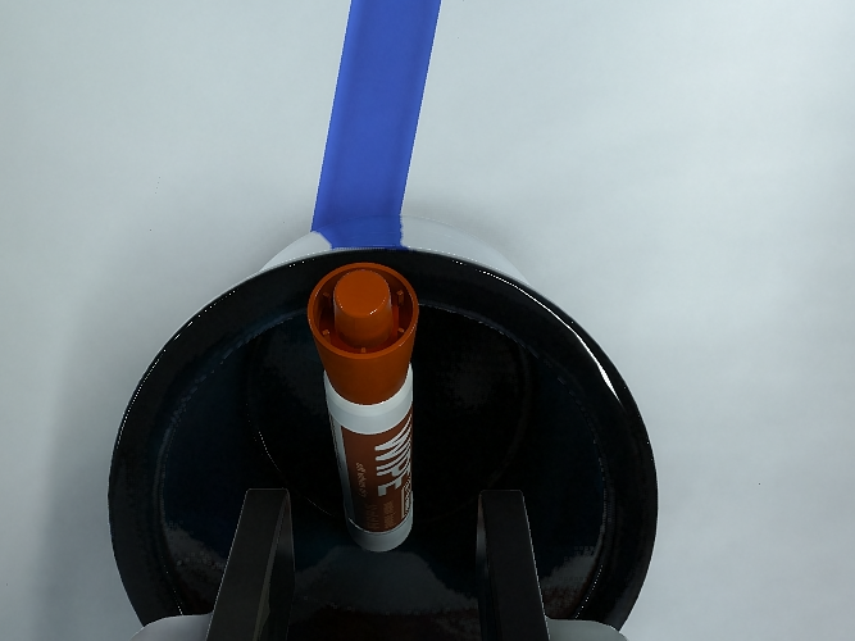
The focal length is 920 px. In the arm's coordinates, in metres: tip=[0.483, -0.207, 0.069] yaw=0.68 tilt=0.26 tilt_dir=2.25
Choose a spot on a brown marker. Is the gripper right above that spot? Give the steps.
Brown marker: pixel (382, 481)
Where the gripper would land: (389, 460)
Gap right in the image: about -0.001 m
Gap up in the image: about -0.008 m
Image right, in the arm's axes = (cos(yaw), sin(yaw)) = (cos(0.68), sin(0.68)) = (0.778, 0.629)
Image up, in the arm's axes = (-sin(yaw), cos(yaw)) = (-0.629, 0.778)
Move = gap right * image right + gap up * image up = -0.001 * (0.778, 0.629) + (-0.008) * (-0.629, 0.778) = (0.004, -0.007) m
Goal = tip + move = (0.483, -0.207) + (0.004, -0.007) = (0.487, -0.214) m
Distance to move = sqrt(0.004^2 + (-0.007)^2) = 0.008 m
Lined up (within 0.02 m)? 0.008 < 0.02, so yes
